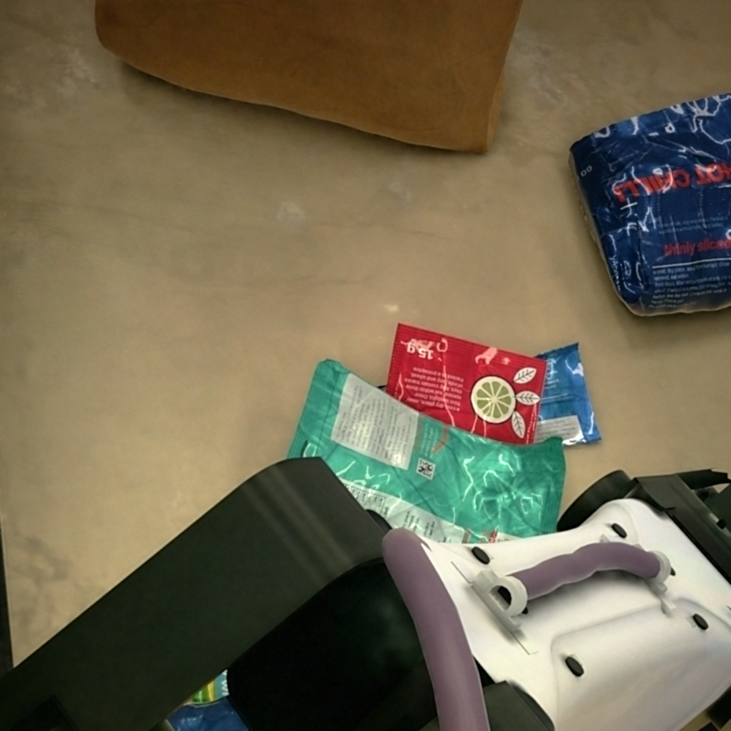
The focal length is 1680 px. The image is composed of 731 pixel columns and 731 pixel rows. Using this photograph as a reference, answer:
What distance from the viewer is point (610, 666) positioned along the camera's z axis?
0.41 meters

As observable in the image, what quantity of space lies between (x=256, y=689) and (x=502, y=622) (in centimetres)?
5.8

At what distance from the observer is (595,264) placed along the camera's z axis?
38.98 inches

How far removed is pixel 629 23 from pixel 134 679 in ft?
2.79

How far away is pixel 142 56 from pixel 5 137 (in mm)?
92

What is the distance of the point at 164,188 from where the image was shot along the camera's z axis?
3.174 ft

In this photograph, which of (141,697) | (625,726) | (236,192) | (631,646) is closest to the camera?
(141,697)

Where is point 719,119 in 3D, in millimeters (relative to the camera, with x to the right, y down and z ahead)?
(213, -148, 1010)

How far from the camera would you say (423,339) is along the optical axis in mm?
888

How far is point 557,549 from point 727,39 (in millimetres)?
752

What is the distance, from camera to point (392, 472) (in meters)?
0.85

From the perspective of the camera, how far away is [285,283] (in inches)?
37.15

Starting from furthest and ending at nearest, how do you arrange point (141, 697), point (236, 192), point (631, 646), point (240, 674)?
point (236, 192)
point (631, 646)
point (240, 674)
point (141, 697)

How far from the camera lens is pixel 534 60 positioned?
1.08 m

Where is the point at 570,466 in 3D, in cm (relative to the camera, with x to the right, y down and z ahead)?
(11.1, 5.4, 90.7)

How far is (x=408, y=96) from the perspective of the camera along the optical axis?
36.54 inches

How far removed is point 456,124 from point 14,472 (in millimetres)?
327

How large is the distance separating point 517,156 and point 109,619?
71.6 centimetres

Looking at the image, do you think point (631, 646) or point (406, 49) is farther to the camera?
point (406, 49)

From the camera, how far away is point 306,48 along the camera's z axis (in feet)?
2.92

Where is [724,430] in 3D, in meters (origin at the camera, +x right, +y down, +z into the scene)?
(0.200, 0.036, 0.937)

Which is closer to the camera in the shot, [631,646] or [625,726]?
[631,646]
